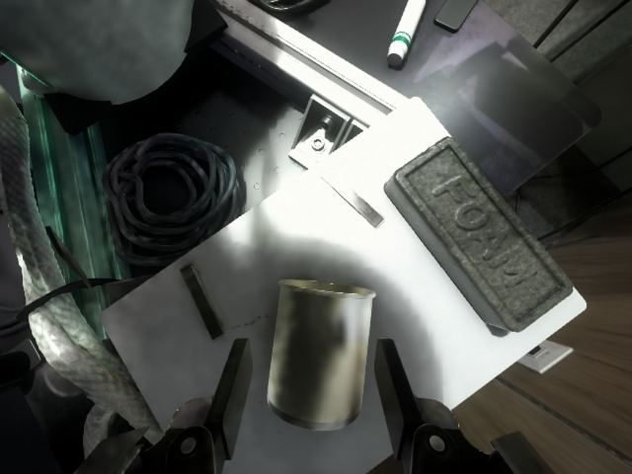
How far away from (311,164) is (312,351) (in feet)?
0.553

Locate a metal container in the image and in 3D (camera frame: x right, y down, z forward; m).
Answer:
(322, 349), at (0.003, 0.057, 0.131)

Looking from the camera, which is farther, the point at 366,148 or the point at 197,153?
the point at 197,153

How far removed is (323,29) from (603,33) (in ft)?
5.477

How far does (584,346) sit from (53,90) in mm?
880

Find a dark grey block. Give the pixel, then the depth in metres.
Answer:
(491, 275), 0.163 metres

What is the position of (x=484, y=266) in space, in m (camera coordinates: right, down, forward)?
(0.106, 0.018, 0.163)

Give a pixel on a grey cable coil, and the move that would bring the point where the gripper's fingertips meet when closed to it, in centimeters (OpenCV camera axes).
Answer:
[173, 147], offset (-13.8, -13.9, 12.9)

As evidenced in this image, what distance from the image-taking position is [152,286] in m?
0.195

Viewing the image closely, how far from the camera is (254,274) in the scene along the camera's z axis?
194mm

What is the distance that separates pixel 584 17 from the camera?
1161mm

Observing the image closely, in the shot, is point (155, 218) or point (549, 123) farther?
point (549, 123)

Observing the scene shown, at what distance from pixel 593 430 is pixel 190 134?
66.3 centimetres

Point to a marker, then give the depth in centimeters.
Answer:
(406, 34), 25.7 centimeters

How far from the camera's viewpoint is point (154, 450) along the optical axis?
0.078 metres

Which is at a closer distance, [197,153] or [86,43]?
[86,43]

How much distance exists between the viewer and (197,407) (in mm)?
89

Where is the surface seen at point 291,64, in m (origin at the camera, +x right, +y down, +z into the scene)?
(-0.021, -0.149, 0.224)

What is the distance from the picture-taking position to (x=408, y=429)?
0.272ft

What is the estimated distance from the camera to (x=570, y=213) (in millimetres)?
1041

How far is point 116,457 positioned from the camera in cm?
6.8
